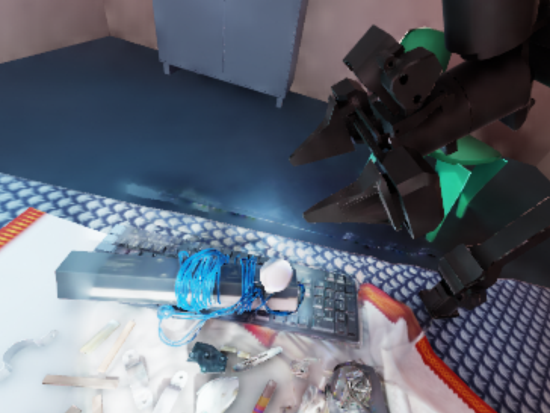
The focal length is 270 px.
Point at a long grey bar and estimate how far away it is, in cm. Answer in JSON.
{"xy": [126, 280], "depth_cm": 36.7}
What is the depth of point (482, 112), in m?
0.218
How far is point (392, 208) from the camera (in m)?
0.201
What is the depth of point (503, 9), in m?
0.168
